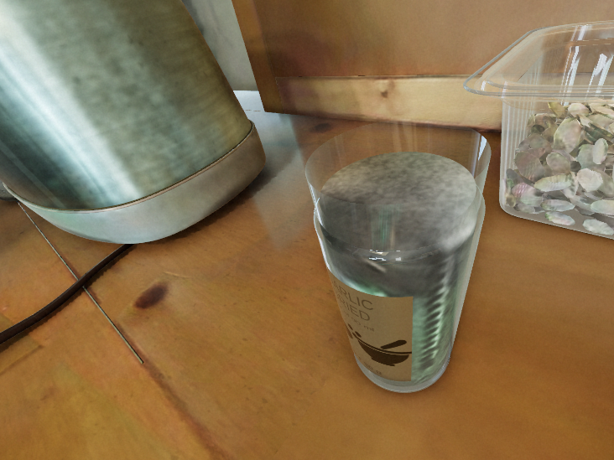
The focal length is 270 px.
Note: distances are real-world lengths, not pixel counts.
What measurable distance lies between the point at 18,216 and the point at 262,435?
38.9 cm

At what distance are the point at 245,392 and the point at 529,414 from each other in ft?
0.369

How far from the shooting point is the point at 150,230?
0.214m

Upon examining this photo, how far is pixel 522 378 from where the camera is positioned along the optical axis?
8.7 centimetres

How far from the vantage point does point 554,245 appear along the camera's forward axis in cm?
12.9

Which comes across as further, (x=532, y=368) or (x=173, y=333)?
(x=173, y=333)

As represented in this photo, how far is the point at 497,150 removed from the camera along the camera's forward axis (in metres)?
0.216

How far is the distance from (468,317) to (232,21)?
0.644 meters

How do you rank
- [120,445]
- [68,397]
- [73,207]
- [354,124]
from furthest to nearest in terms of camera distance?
[354,124], [73,207], [68,397], [120,445]

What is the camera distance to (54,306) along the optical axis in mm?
196

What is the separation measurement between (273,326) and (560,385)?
12.6cm

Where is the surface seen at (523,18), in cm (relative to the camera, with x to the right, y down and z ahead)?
(16.1, -15.3, 19.4)

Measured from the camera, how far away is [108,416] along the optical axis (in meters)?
0.128

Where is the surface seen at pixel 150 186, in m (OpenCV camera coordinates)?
(-0.099, -0.026, 0.203)

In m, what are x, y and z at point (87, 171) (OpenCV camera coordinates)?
(-0.128, -0.032, 0.193)

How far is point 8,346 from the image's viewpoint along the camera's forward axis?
184 millimetres

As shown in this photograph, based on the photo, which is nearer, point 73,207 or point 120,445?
point 120,445

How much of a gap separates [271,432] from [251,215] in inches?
6.33

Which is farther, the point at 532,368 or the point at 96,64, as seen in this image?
the point at 96,64

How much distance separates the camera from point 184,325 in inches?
6.23

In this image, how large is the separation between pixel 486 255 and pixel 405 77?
21.8 centimetres

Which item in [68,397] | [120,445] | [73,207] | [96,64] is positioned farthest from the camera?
[73,207]

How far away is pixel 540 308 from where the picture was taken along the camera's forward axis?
10.5 centimetres
